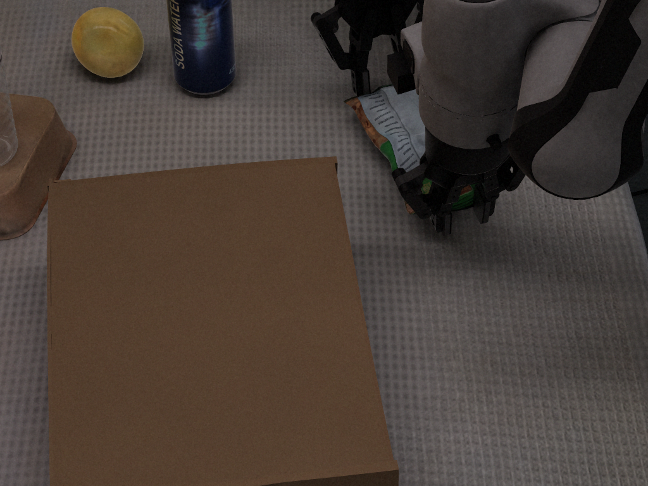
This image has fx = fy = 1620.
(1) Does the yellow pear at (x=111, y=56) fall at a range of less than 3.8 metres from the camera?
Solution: Yep.
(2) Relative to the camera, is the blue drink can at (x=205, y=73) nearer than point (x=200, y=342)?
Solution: Nope.
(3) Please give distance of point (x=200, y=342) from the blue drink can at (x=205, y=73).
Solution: I get 0.46 metres.
